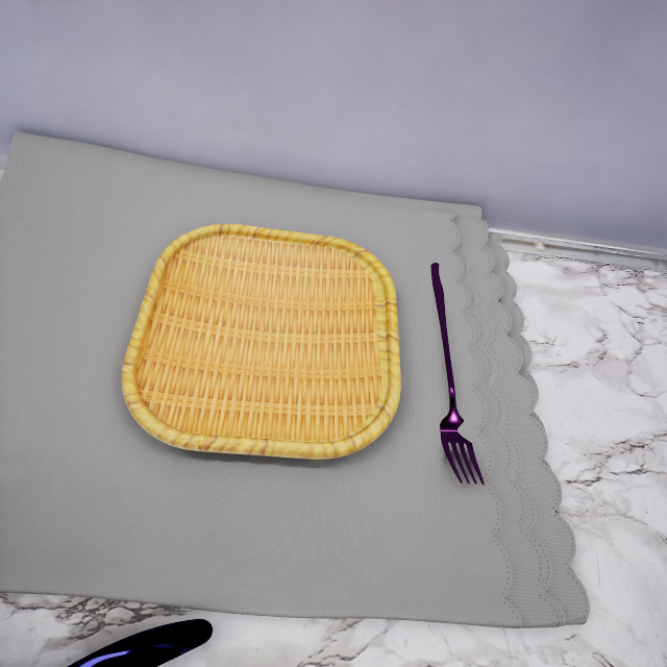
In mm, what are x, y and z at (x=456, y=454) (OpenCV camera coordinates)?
(91, 89, 323)

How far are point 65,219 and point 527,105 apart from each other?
41.7cm

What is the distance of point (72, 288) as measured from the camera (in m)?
0.36

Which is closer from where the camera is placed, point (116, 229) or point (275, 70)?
point (275, 70)

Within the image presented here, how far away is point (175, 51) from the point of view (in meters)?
0.35

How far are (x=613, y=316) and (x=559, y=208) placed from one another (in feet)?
0.42

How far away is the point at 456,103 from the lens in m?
0.38

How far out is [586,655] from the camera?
0.28 metres

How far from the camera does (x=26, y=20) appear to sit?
1.096ft

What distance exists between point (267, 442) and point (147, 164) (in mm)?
307

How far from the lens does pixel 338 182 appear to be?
453 mm

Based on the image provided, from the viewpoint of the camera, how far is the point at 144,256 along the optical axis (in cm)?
38.6

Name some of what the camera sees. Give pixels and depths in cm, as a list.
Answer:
- purple fork (448, 434): 33.6 cm
- orange woven square plate (246, 350): 34.5 cm

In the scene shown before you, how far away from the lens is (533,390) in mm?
356

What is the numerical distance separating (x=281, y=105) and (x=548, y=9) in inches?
8.42

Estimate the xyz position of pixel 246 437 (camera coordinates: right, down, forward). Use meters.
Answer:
(-0.058, 0.069, 0.294)

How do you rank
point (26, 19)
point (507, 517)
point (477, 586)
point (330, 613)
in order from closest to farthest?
point (330, 613) < point (477, 586) < point (507, 517) < point (26, 19)

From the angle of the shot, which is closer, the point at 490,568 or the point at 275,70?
the point at 490,568
